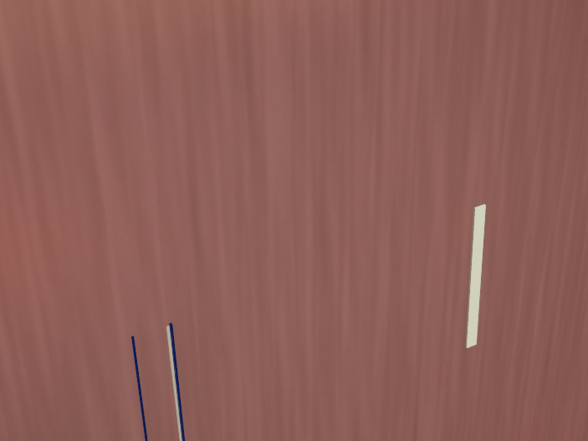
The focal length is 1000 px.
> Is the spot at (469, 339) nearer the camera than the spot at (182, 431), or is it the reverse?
That's the spot at (182, 431).
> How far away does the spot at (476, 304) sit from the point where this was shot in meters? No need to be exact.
I'd say 1.4 meters.
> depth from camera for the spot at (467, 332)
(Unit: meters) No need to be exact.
It's about 1.4 meters away.
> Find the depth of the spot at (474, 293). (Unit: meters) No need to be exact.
Close to 1.4 meters.
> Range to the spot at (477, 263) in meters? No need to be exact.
Around 1.4 meters.
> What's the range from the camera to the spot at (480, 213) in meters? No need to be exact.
1.3 meters, roughly.
